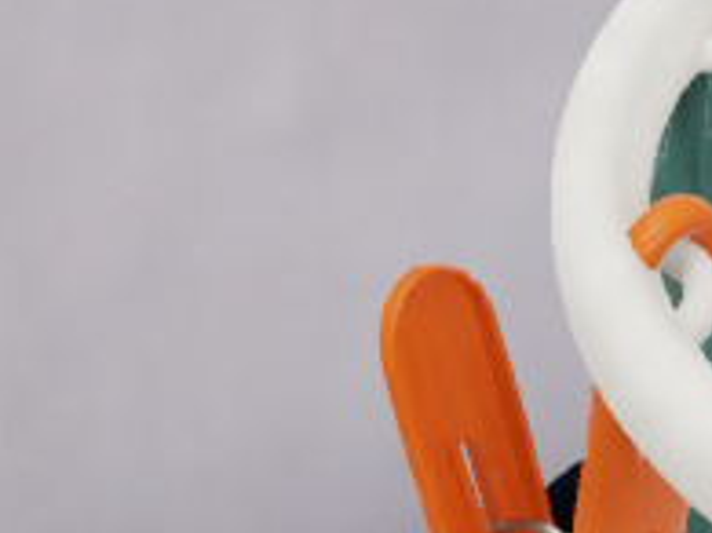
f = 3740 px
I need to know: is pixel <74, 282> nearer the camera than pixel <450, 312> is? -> no
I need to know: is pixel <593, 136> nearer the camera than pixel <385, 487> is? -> yes
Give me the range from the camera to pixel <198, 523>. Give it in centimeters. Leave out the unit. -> 91.3
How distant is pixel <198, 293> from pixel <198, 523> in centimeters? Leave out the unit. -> 7.5
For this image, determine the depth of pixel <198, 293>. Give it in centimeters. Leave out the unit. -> 86.4
